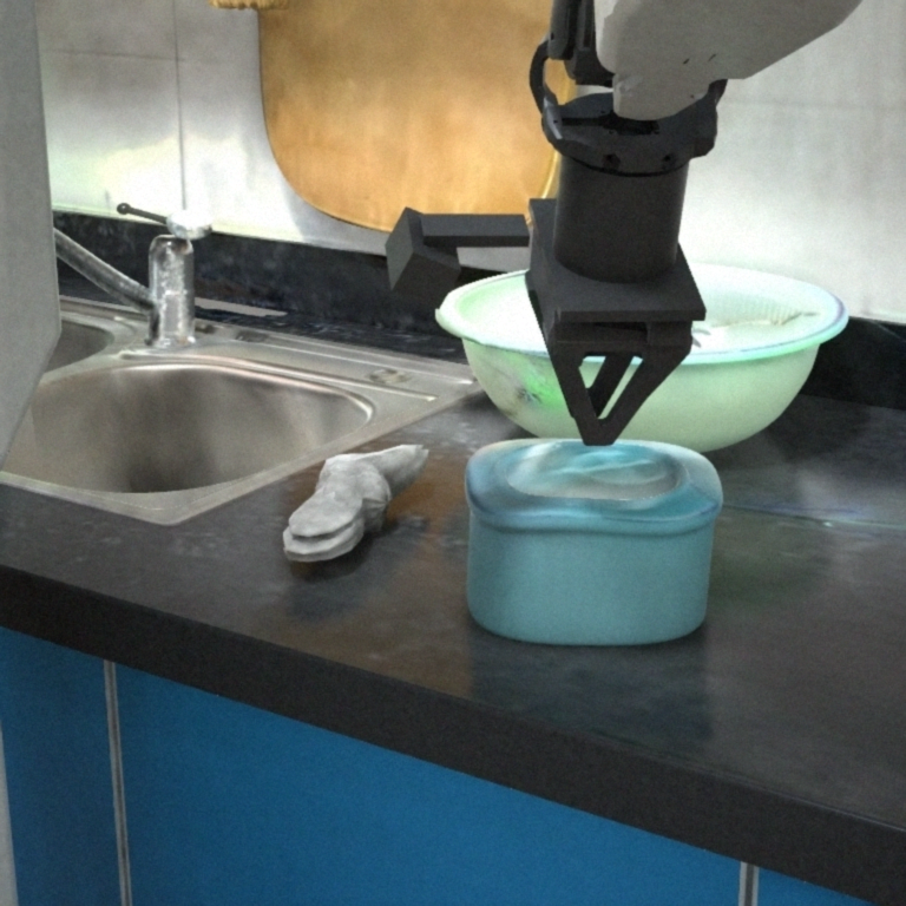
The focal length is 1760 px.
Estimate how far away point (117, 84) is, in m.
1.635
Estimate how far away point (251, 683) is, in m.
0.913
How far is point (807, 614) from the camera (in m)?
0.932
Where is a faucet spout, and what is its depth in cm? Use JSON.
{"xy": [67, 248], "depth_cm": 144.6}
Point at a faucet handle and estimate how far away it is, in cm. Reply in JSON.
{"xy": [181, 221], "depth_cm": 145.6}
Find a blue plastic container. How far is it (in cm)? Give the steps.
Pixel: (571, 526)
Endpoints: (468, 542), (712, 542)
Size in the image = 712 - 468 = 244 px
Actual size: about 12.5 cm
Depth = focal length * actual size / size in the image = 1760 * 12.5 / 244 = 90.2 cm
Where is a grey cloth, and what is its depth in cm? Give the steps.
Pixel: (341, 488)
Endpoints: (319, 475), (383, 522)
Size in the image = sqrt((383 - 319)^2 + (522 - 475)^2) = 79 px
Actual size: about 4.7 cm
Depth = focal length * actual size / size in the image = 1760 * 4.7 / 79 = 104.7 cm
